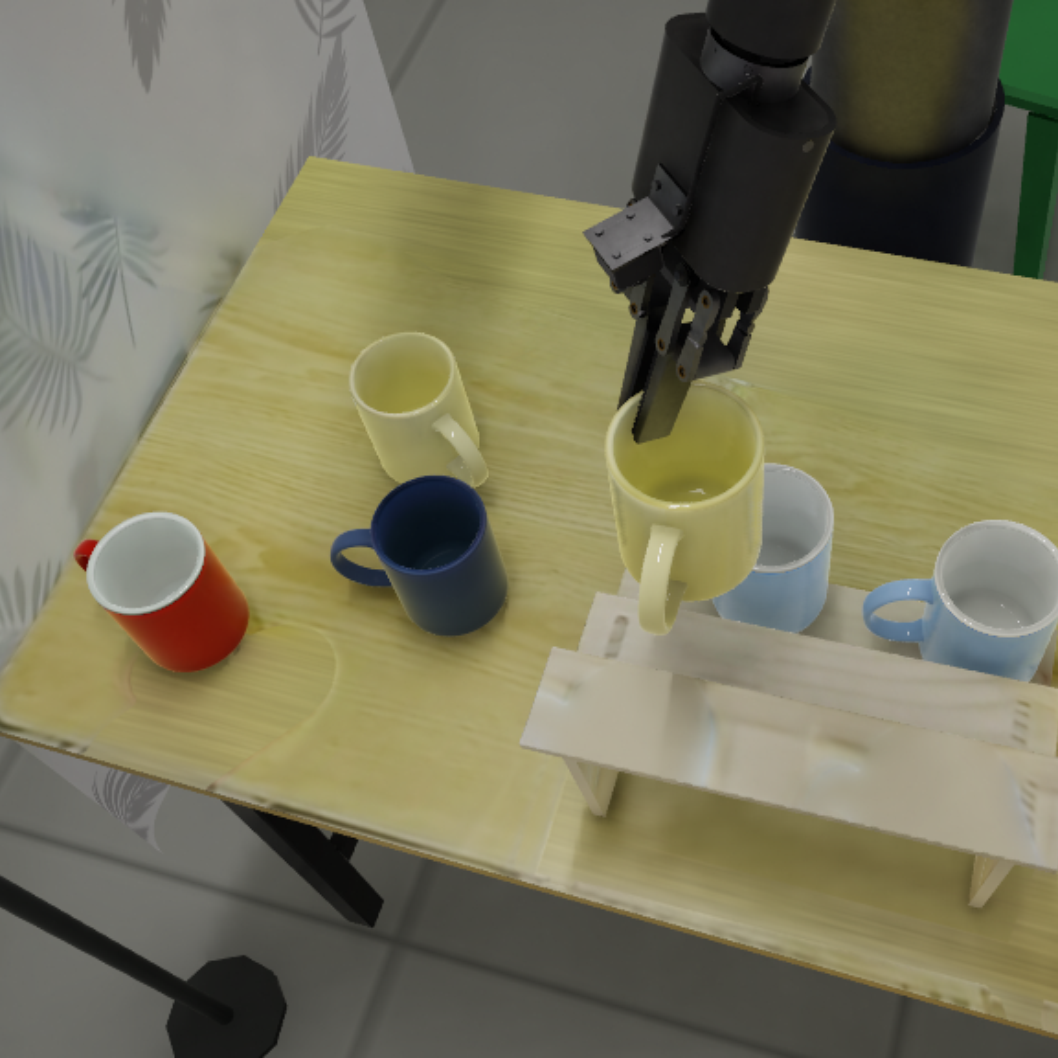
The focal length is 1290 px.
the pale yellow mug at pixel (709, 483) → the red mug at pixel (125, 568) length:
45 centimetres.
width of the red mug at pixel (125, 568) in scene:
8 centimetres.
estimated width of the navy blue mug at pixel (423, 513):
12 centimetres.
